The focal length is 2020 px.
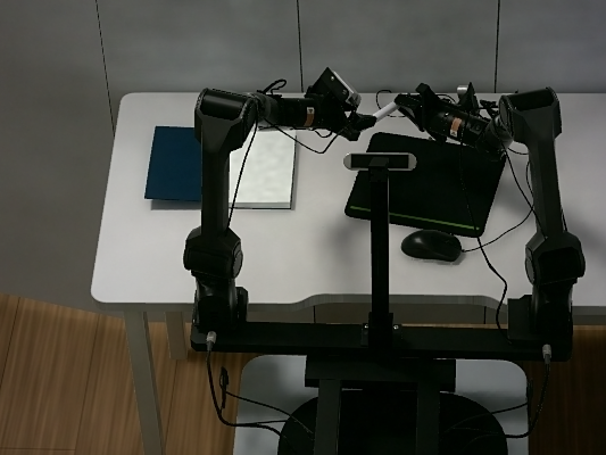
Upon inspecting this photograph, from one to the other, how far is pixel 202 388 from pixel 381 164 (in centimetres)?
139.1

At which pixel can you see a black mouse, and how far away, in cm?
[425,240], 386.4 cm

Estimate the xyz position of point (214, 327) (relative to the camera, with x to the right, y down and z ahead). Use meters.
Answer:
(-0.163, 0.182, 3.712)

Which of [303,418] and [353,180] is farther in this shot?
[353,180]

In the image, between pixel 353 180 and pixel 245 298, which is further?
pixel 353 180

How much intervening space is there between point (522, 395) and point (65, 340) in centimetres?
138.2

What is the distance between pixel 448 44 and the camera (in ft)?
13.559

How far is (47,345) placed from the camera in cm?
475.8

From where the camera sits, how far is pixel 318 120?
3828 mm

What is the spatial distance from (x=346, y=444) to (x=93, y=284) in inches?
22.83

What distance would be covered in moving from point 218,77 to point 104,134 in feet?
1.016

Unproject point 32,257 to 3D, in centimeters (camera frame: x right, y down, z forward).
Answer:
(-63.2, 7.0, 473.4)

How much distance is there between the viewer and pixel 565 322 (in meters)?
3.643

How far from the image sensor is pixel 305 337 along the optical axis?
12.139 feet

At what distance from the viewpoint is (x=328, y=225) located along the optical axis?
12.979 ft

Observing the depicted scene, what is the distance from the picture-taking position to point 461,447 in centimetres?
369.5

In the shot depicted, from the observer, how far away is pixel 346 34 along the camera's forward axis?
4124 millimetres
